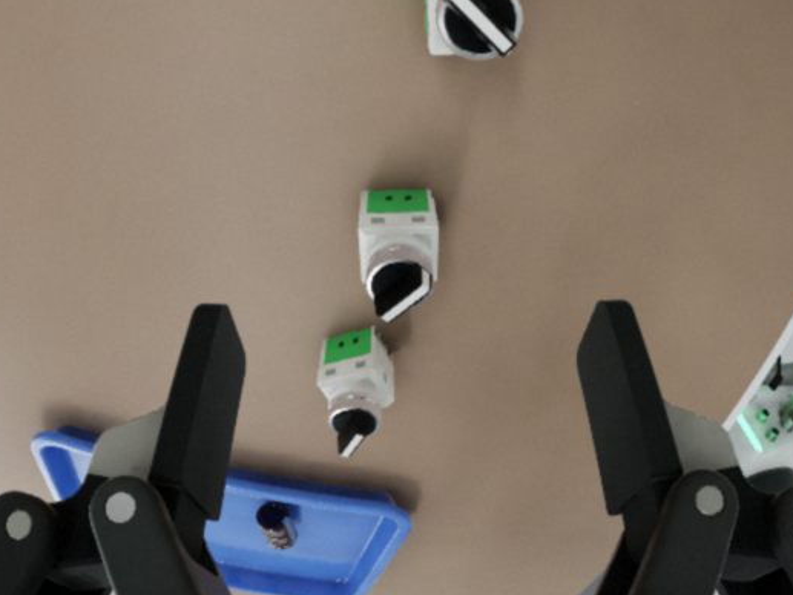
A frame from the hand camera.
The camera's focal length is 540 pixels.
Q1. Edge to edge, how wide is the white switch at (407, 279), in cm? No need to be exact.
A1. approximately 3 cm

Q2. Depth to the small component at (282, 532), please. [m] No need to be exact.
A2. approximately 0.41 m

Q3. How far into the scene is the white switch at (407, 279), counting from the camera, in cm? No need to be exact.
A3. approximately 22 cm

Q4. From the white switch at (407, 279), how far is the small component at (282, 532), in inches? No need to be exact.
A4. approximately 13 in

